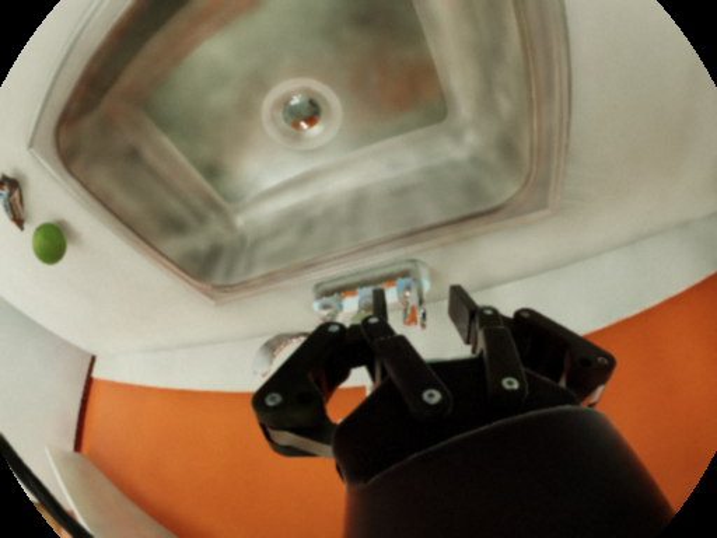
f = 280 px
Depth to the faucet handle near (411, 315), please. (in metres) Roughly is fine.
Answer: 0.27 m.
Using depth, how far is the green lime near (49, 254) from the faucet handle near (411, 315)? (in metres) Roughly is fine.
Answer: 0.47 m.
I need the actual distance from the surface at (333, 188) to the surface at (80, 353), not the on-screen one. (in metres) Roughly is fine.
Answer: 1.41 m.
